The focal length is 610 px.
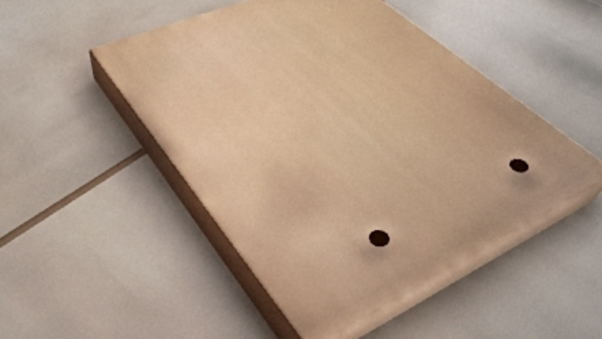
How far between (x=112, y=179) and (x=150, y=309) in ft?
0.096

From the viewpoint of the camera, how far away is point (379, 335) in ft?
0.317

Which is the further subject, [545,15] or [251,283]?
[545,15]

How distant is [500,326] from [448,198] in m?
0.022

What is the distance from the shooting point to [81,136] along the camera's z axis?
118 mm

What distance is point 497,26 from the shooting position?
16.0 centimetres

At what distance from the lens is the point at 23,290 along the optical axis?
9.3 centimetres

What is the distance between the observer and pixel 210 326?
0.307 ft

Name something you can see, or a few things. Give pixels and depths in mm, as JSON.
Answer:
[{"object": "small tan wood block", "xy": [375, 200], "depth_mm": 105}]

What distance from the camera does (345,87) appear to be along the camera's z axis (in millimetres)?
125

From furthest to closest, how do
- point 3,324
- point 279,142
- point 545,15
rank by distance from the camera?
point 545,15, point 279,142, point 3,324

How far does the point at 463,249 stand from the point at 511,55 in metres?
0.070

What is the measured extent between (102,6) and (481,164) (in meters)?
0.098

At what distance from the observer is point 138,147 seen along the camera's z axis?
0.387 feet

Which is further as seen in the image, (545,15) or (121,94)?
(545,15)

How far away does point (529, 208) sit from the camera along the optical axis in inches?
4.24

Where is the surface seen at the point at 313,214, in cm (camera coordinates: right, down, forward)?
(0.2, 0.7, 10.1)

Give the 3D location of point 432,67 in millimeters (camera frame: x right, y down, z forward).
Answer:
(27, -21, 132)
